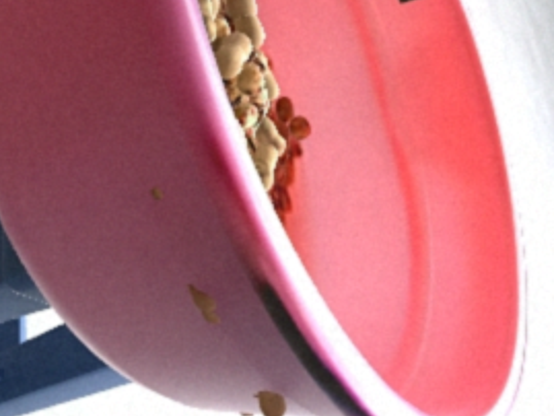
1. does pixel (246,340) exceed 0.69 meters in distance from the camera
no
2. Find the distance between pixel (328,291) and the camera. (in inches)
approx. 26.7 inches
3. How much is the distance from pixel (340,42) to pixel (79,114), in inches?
approx. 13.1 inches
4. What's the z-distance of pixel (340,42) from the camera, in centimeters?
approx. 72.0 centimeters
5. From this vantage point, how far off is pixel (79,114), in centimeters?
approx. 41.6 centimeters
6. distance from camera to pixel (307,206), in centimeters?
approx. 71.7 centimeters
